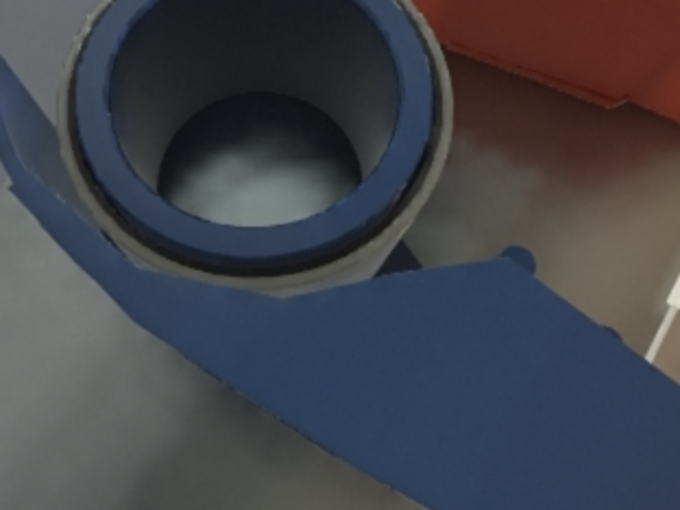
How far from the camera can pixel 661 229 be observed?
0.20 m

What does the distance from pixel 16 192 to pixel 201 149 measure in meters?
0.09

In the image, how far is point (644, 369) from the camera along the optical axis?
0.12m

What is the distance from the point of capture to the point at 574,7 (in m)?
0.17

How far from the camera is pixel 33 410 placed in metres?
0.17

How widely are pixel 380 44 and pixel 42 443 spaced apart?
0.427ft

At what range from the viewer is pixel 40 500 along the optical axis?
16.9 centimetres

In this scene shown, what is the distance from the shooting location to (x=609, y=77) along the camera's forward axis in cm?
19.7

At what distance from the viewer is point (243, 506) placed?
0.17 m

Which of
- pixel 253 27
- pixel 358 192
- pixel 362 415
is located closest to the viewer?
pixel 362 415

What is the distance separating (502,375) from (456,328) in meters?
0.01

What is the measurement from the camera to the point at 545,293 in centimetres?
11.6

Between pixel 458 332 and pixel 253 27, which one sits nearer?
pixel 458 332

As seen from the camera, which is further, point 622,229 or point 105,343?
point 622,229

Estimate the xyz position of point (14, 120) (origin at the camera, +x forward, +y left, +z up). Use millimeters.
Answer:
(122, 64, 26)

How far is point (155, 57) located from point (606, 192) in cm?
13.7

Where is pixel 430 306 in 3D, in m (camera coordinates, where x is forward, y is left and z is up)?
(0.114, -0.014, -0.008)
